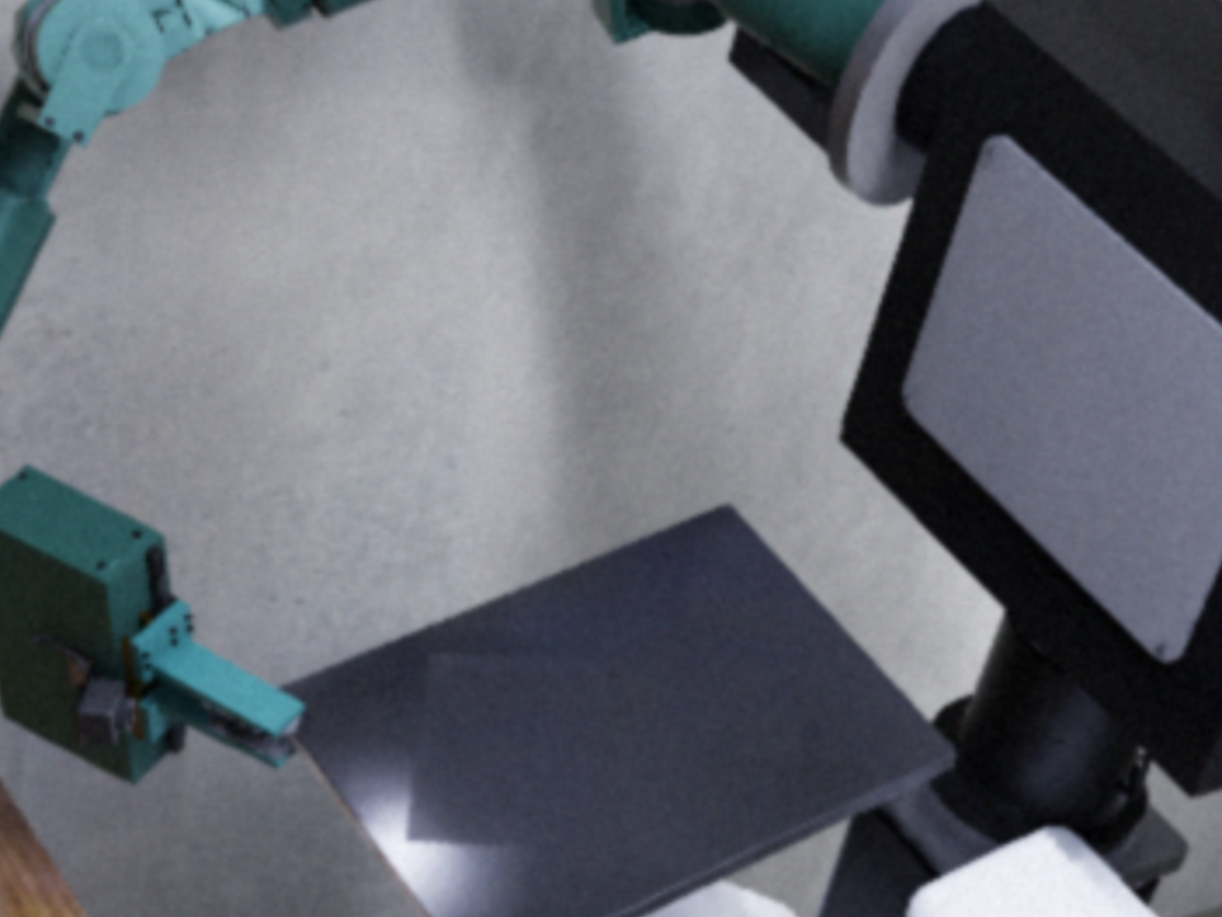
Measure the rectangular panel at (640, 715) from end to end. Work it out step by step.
Actual span ≈ 27.9 cm
Edge pixels: (368, 847), (836, 621)
Apparent span = √((836 - 368)² + (847 - 621)²) = 520 px
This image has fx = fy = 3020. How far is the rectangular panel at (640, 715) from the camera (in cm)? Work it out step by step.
Depth = focal length · actual span / apparent span = 3020 · 27.9 / 520 = 162.0 cm
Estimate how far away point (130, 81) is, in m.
1.541
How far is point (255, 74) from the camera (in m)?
1.882
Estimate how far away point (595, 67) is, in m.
2.048
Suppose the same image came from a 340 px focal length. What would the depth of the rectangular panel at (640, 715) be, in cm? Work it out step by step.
Depth = focal length · actual span / apparent span = 340 · 27.9 / 520 = 18.2 cm
